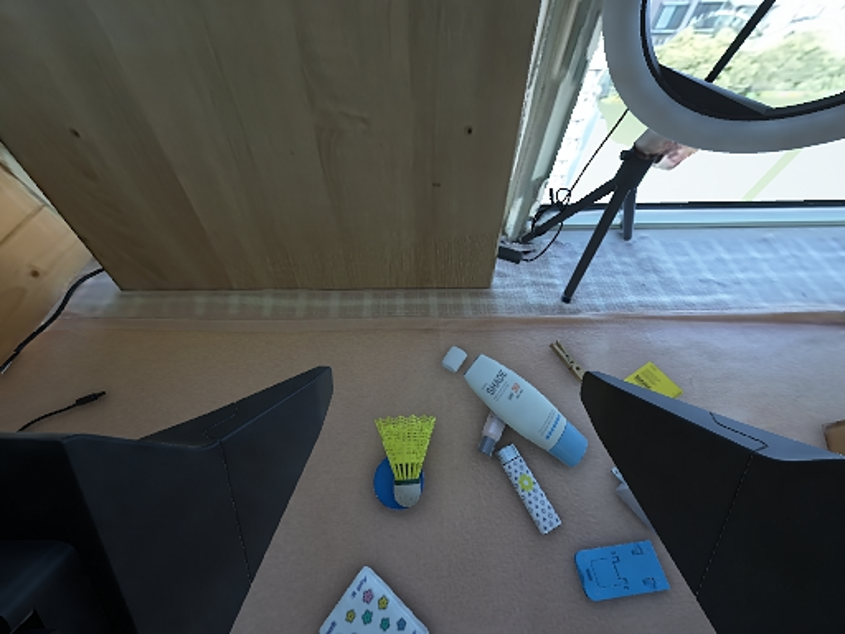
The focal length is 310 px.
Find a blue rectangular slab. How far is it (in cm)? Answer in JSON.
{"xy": [632, 573], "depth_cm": 29.3}
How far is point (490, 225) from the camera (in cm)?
41.3
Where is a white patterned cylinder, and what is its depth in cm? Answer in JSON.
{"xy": [535, 504], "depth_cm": 31.9}
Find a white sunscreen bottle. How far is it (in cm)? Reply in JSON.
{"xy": [504, 388], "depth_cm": 35.3}
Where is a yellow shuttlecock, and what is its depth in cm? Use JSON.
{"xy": [401, 492], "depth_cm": 30.2}
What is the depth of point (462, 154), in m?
0.356
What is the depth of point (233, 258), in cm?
44.6
